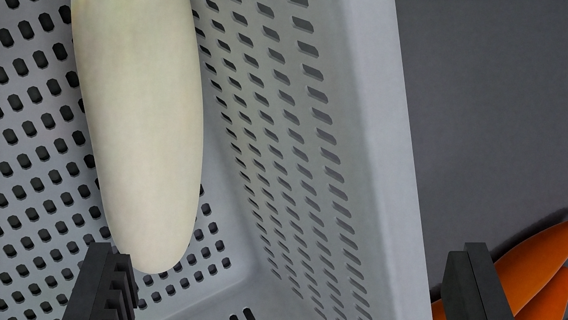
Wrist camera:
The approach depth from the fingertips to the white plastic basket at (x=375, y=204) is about 0.065 m.
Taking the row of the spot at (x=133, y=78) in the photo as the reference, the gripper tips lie below it.
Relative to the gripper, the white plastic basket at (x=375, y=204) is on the right.
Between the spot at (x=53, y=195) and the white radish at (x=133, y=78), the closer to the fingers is the white radish.
